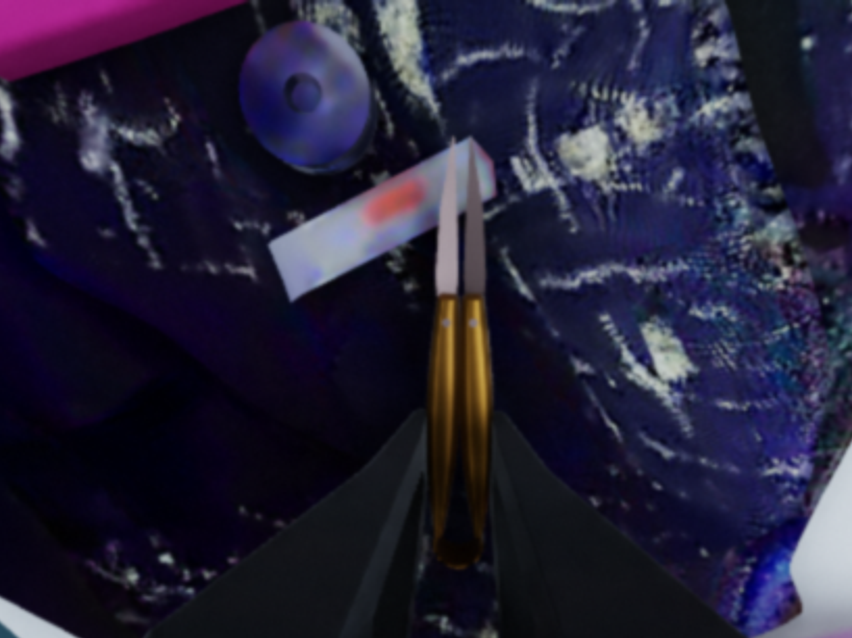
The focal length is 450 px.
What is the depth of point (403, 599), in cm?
9.2
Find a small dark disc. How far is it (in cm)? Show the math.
Location: (311, 126)
Opposite edges: (250, 128), (365, 71)
Apparent size = sqrt((365 - 250)^2 + (128 - 71)^2) = 128 px
Real size ≈ 2.7 cm
Distance = focal length * real size / apparent size = 450 * 2.7 / 128 = 9.5 cm
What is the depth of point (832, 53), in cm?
12.1
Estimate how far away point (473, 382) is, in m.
0.104
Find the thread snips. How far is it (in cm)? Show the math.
Location: (453, 322)
Opposite edges: (429, 353), (489, 353)
Apparent size = 489 - 429 = 60 px
Real size ≈ 1.4 cm
Distance = focal length * real size / apparent size = 450 * 1.4 / 60 = 10.5 cm
